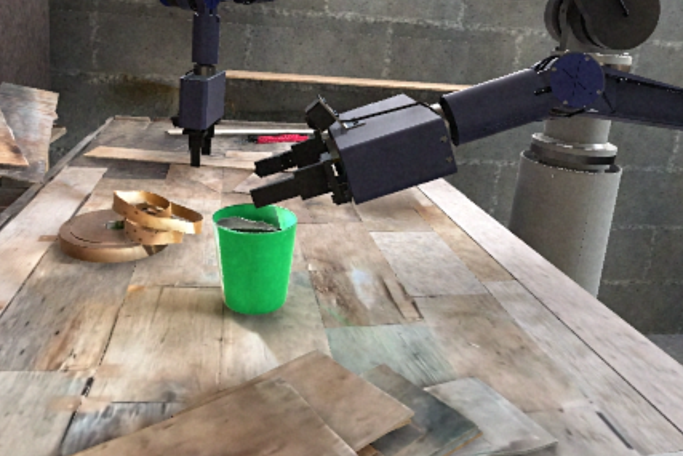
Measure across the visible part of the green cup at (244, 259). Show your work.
Real size ≈ 7.1 cm
Opposite edges: (217, 259), (292, 259)
Apparent size = 292 - 217 = 75 px
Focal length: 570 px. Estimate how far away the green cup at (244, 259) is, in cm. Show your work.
Depth = focal length × real size / apparent size = 570 × 7.1 / 75 = 54.0 cm
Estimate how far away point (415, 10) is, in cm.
161.6
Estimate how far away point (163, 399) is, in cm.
41.9
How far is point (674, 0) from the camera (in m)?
1.739
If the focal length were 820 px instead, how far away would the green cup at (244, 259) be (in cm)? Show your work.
Depth = focal length × real size / apparent size = 820 × 7.1 / 75 = 77.6 cm
